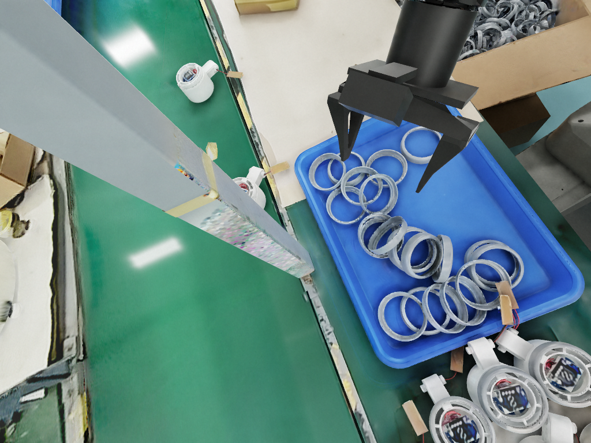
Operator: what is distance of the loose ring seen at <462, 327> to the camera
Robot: approx. 358mm
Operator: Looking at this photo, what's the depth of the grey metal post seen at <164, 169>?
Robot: approx. 134mm
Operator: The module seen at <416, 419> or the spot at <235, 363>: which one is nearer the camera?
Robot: the module seen at <416, 419>
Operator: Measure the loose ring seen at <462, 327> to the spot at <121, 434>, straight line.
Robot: approx. 504mm
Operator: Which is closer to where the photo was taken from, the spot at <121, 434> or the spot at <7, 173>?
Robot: the spot at <121, 434>
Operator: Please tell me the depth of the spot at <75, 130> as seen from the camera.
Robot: approx. 101mm
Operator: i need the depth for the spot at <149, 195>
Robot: approx. 147mm
